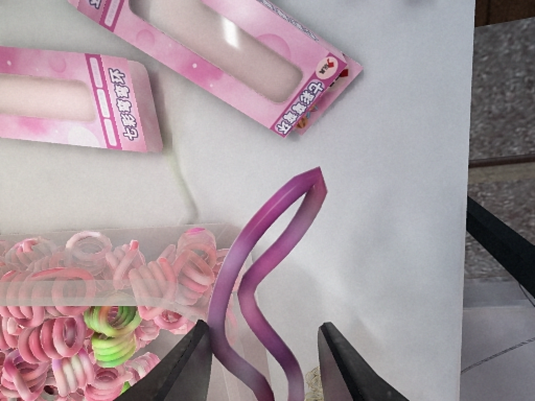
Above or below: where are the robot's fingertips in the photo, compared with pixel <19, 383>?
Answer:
above
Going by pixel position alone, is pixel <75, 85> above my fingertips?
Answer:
yes
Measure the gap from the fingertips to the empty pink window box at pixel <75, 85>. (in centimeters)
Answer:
25.7 cm
